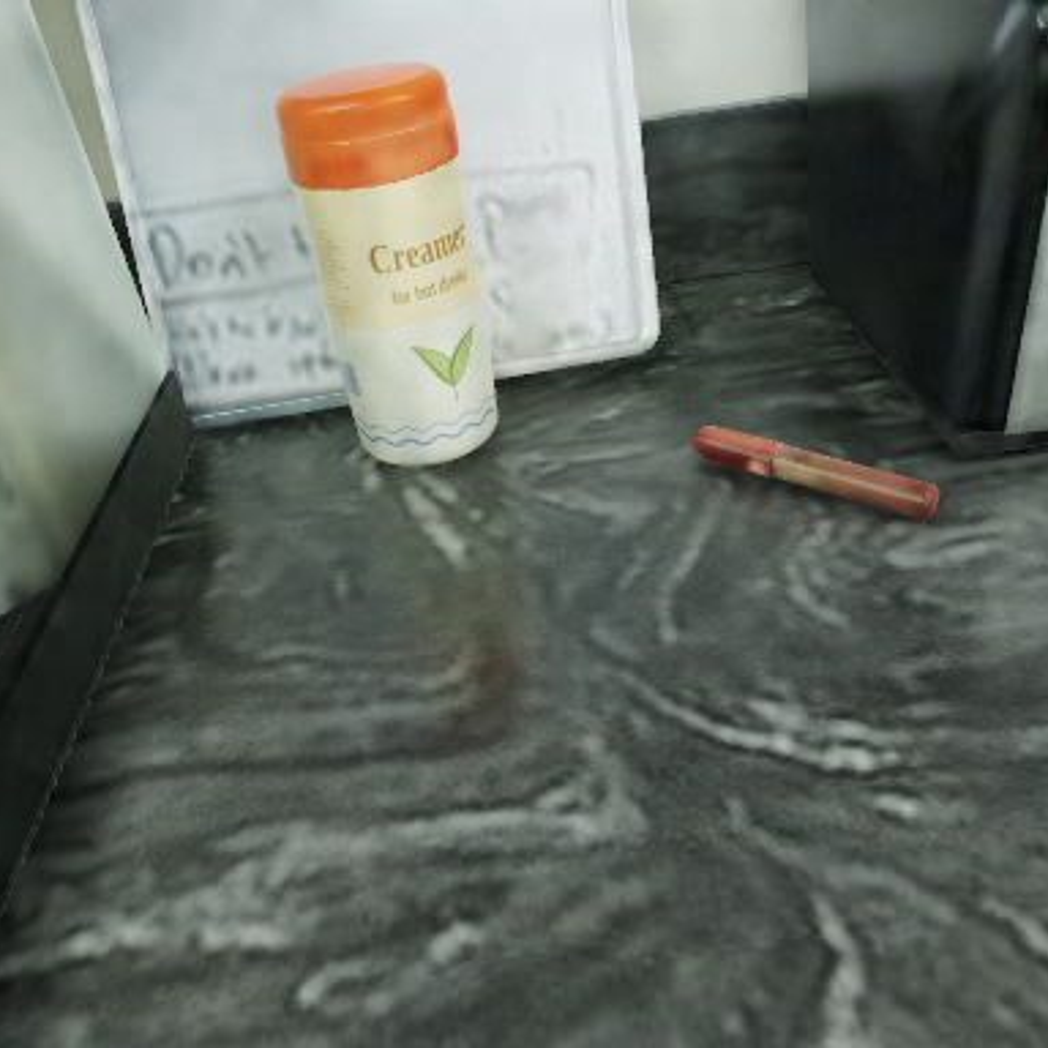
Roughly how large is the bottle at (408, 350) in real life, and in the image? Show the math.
Real span ≈ 13.2 cm
Edges: (378, 185), (429, 463)
Span in pixels = √((429 - 378)² + (463 - 185)²) = 283 px
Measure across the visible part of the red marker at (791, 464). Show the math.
Real span ≈ 10.7 cm
Edges: (693, 438), (936, 504)
Span in pixels = √((936 - 693)² + (504 - 438)²) = 252 px
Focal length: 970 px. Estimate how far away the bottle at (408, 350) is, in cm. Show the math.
Depth = focal length × real span / span in pixels = 970 × 13.2 / 283 = 45.2 cm
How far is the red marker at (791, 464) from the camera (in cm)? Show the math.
Depth = focal length × real span / span in pixels = 970 × 10.7 / 252 = 41.2 cm
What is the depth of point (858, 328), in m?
0.51
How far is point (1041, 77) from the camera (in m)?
0.33
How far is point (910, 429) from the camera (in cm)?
44.6
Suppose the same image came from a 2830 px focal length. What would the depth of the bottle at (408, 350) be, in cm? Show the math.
Depth = focal length × real span / span in pixels = 2830 × 13.2 / 283 = 132.0 cm
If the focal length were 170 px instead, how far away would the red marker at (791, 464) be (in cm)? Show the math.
Depth = focal length × real span / span in pixels = 170 × 10.7 / 252 = 7.2 cm
